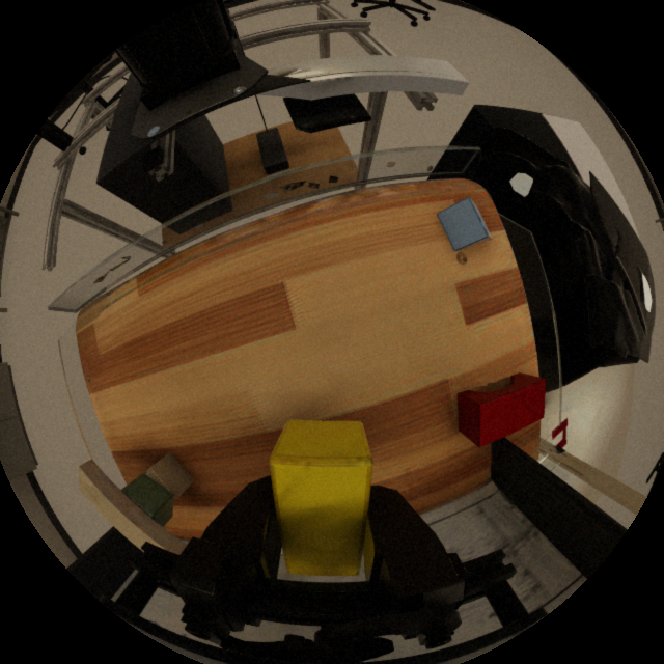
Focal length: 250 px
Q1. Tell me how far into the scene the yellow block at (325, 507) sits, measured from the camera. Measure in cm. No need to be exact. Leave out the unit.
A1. 6

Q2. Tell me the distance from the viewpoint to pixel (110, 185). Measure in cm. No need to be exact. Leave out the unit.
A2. 24

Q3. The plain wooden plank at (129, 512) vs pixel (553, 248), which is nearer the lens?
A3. plain wooden plank at (129, 512)

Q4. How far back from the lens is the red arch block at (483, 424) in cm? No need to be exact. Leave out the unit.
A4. 12

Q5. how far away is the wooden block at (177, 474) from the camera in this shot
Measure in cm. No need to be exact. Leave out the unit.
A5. 14

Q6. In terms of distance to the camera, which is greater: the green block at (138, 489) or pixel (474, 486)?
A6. pixel (474, 486)

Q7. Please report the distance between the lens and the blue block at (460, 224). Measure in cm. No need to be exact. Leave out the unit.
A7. 14

